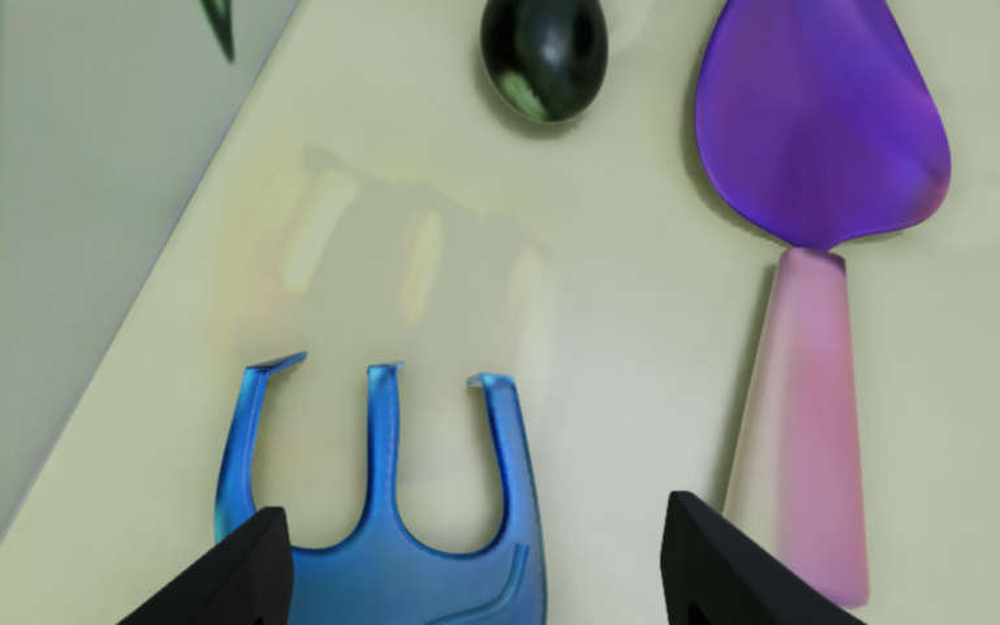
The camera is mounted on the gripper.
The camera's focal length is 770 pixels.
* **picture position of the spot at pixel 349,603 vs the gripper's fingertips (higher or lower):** lower
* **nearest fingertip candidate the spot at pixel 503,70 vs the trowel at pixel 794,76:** spot at pixel 503,70
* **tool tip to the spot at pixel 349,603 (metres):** 0.083
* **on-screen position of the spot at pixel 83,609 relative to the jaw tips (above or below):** below
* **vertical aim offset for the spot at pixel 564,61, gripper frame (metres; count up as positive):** 0.041
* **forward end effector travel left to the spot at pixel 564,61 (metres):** 0.143
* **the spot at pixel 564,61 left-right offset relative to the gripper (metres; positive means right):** 0.024
